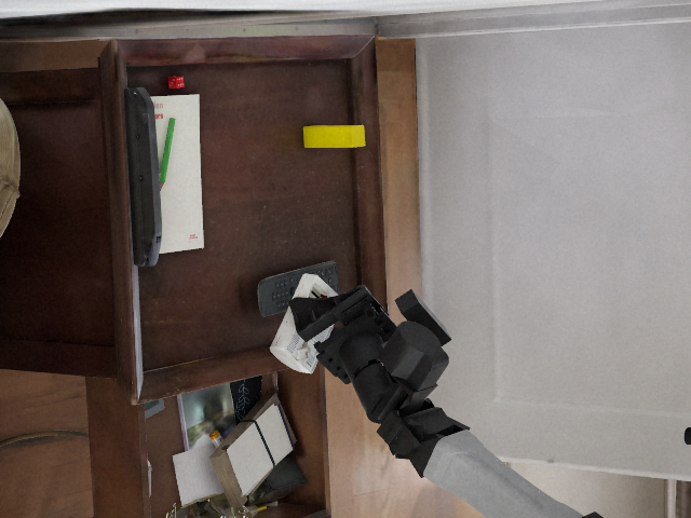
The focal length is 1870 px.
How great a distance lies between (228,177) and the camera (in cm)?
234.9

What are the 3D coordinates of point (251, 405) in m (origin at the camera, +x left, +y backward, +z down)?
(0.129, -2.556, 0.200)

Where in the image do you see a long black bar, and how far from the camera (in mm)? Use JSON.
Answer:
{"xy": [146, 172], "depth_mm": 2172}

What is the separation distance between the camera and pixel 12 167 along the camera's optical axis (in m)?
1.775

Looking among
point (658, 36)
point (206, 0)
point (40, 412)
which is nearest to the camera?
point (206, 0)

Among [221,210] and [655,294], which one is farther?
[655,294]

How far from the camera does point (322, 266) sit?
2479 mm

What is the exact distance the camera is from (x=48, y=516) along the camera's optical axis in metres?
3.018

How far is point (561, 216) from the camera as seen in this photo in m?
3.611

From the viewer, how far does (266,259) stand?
7.911ft

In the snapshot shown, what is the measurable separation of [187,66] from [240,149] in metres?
0.140

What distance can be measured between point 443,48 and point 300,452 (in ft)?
4.464

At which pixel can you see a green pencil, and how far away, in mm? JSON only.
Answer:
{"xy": [166, 142], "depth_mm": 2242}

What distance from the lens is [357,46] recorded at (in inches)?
99.20

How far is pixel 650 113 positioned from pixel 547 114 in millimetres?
222

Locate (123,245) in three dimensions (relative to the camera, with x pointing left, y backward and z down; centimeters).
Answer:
(25.8, -217.2, -1.6)

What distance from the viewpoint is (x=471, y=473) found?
7.005ft

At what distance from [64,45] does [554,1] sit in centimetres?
90.9

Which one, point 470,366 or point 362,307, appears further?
point 470,366

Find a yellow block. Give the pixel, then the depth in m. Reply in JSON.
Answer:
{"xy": [350, 140], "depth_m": 2.419}
